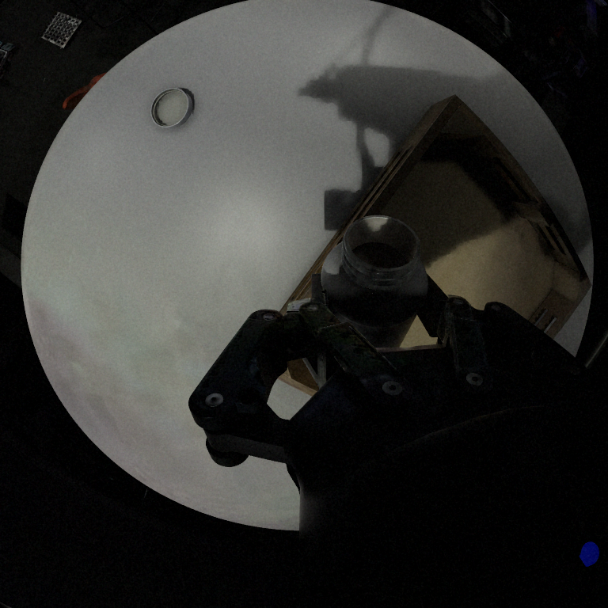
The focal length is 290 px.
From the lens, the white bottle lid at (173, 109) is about 215 mm away.
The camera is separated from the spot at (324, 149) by 238 mm.
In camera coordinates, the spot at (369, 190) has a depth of 244 mm.
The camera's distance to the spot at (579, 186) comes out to 234 mm.
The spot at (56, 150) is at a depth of 220 mm.
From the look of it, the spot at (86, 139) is 220 mm from the camera.
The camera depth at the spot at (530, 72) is 236 mm.
